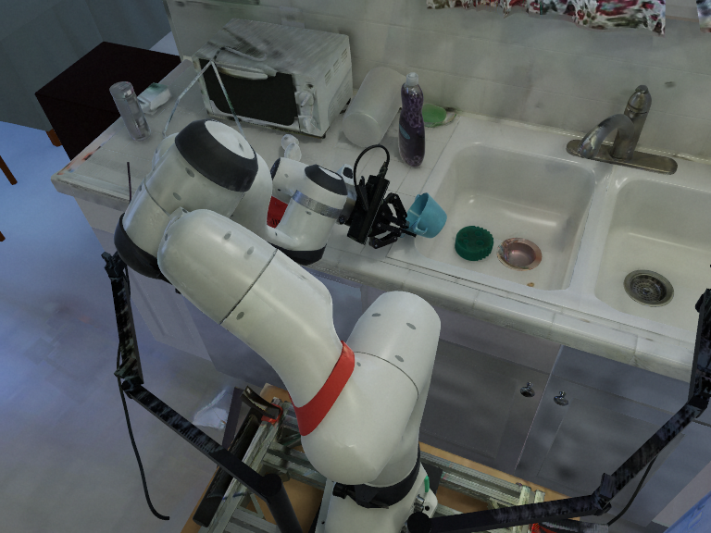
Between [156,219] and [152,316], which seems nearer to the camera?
[156,219]

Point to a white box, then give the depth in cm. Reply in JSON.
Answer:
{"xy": [151, 99], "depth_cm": 171.6}

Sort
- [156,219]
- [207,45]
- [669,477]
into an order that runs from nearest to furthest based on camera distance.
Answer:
1. [156,219]
2. [669,477]
3. [207,45]

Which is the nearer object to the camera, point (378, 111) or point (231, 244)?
point (231, 244)

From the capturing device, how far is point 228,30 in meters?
1.627

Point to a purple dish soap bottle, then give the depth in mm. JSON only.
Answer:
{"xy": [411, 109], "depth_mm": 1382}

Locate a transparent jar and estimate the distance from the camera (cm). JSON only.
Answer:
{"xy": [123, 96], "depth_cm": 154.1}

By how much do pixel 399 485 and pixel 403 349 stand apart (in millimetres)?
253

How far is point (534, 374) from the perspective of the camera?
1343 mm

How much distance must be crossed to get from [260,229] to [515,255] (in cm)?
87.9

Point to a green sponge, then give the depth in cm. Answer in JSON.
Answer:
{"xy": [476, 241], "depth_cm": 154.6}

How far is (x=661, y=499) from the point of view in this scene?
1513mm

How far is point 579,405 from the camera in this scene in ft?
4.503

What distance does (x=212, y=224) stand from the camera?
0.641 metres

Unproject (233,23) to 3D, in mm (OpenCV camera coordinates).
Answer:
(-342, -683, 1653)

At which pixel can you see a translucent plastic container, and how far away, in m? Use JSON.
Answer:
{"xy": [379, 103], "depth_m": 1.517}

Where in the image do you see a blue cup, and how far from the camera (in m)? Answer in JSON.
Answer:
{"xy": [434, 217], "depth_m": 1.271}

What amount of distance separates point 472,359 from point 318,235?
549mm

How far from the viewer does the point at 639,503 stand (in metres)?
1.577

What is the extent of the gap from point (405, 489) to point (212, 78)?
119.4 centimetres

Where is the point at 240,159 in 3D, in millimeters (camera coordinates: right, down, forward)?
(-134, -124, 684)

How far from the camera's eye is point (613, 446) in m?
1.428

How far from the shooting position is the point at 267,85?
4.991 feet
